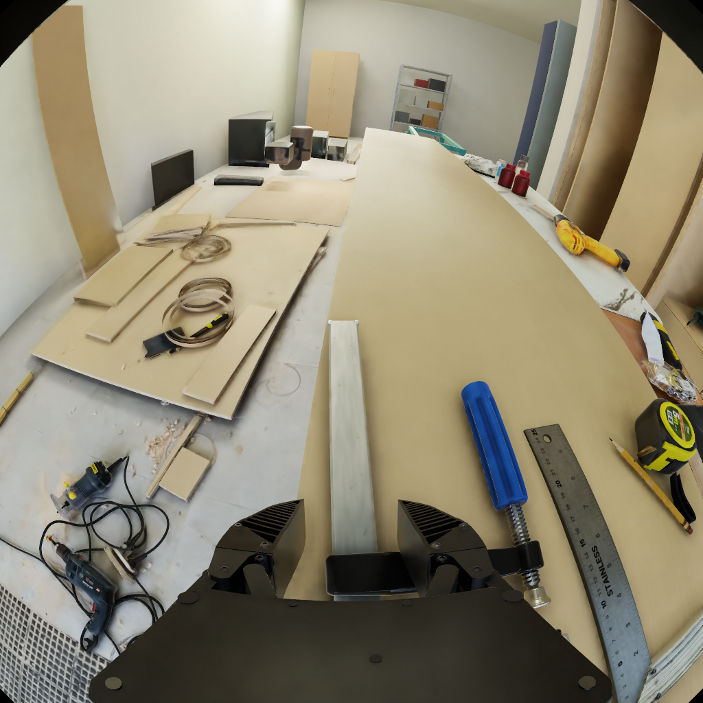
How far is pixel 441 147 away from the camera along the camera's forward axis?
1.378 meters

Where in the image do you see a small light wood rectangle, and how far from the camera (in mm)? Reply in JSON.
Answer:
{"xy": [190, 475], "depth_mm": 934}

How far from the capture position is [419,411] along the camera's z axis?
246 mm

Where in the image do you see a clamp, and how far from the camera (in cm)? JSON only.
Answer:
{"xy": [349, 502], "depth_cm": 17.7}

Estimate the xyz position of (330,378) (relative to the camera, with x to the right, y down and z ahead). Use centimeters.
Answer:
(-1.5, 2.0, 24.1)

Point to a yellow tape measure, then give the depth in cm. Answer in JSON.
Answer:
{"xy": [663, 448], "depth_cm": 19.2}

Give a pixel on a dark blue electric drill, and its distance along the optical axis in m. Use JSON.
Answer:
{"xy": [77, 572], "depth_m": 0.578}

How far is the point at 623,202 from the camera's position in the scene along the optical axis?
1.066 meters

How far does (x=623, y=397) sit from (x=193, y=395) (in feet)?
3.910

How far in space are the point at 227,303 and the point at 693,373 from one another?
6.430ft

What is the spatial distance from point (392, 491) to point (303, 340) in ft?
4.255

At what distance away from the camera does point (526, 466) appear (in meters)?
0.217

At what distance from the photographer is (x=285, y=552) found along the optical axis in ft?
0.390

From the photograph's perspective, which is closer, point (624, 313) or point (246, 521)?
point (246, 521)

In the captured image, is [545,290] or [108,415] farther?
[108,415]

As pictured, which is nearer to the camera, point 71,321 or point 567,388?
point 567,388

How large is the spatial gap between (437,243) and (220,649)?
1.675 feet

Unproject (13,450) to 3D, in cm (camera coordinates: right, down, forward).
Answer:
(-138.0, 40.2, 82.6)

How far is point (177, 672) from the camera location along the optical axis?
31 millimetres

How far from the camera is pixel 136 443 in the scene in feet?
3.263

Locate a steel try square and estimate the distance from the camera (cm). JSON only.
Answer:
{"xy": [612, 608], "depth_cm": 12.8}

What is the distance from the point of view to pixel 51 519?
70.6 centimetres
